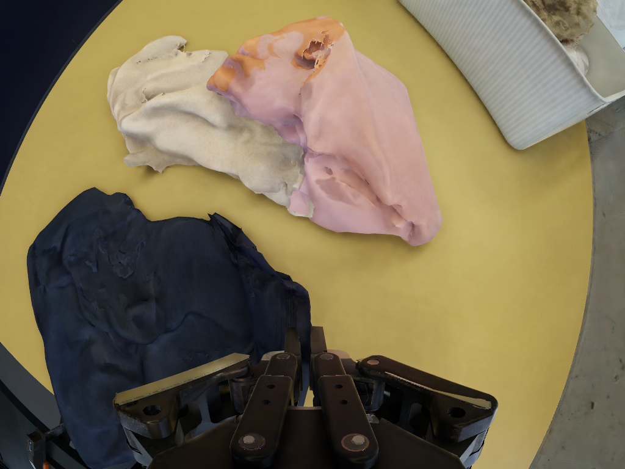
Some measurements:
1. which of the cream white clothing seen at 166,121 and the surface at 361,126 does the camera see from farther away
cream white clothing seen at 166,121
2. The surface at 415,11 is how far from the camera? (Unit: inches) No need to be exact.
13
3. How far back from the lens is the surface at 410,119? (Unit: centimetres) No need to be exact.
24
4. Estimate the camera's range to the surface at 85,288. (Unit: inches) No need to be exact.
9
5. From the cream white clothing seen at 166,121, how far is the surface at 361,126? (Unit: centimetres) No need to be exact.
20
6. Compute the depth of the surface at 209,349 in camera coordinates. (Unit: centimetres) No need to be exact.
24
